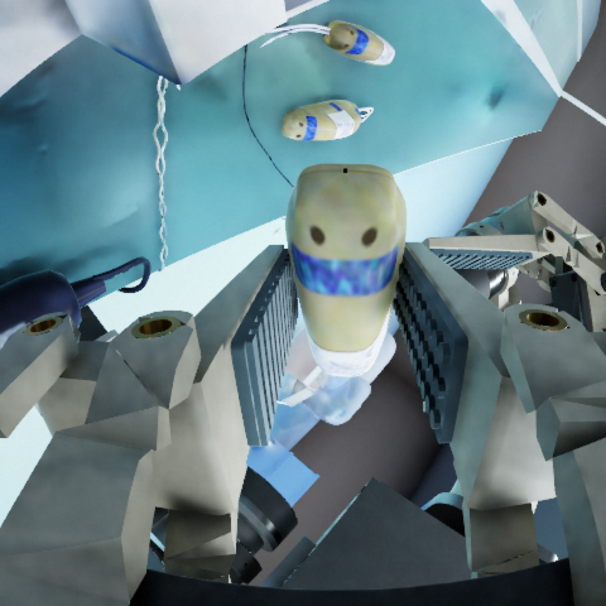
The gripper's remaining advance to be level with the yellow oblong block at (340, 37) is 20.4 centimeters.
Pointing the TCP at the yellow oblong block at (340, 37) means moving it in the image up.
